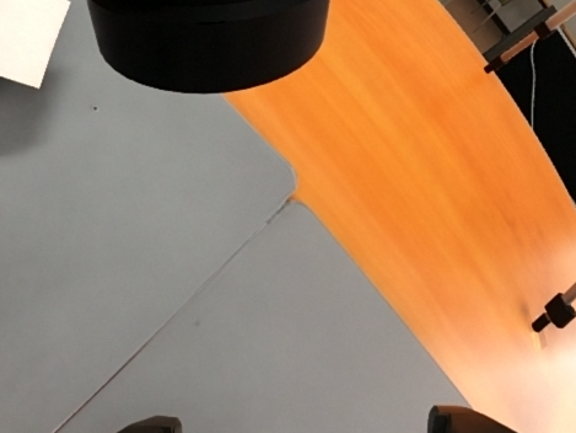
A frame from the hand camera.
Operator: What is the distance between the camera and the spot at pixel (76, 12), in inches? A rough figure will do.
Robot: Approximately 6 in
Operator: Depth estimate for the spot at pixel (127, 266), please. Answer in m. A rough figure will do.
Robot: Approximately 0.14 m
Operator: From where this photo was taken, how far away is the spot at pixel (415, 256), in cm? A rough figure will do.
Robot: Approximately 25 cm
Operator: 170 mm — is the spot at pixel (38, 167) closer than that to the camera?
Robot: Yes
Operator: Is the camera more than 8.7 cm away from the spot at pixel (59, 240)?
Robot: Yes
